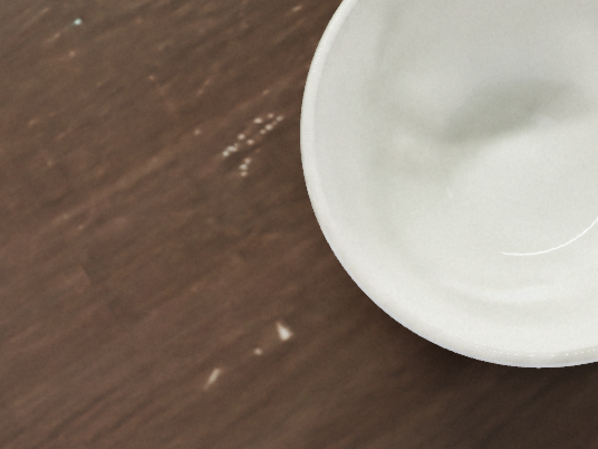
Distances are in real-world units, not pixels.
Give an estimate of the distance between pixel (90, 420) and pixel (253, 228). A rough figure will do.
=> 7 cm
What's the 3D distance pixel (595, 118) to pixel (560, 312)? A rough figure will do.
=> 6 cm
What's the range from the camera to pixel (560, 312)? A rough figure will do.
=> 55 cm
Range to pixel (253, 228)? A rough figure will do.
=> 59 cm
Tell me the distance from the viewpoint to pixel (595, 118). A rough figure will do.
=> 57 cm
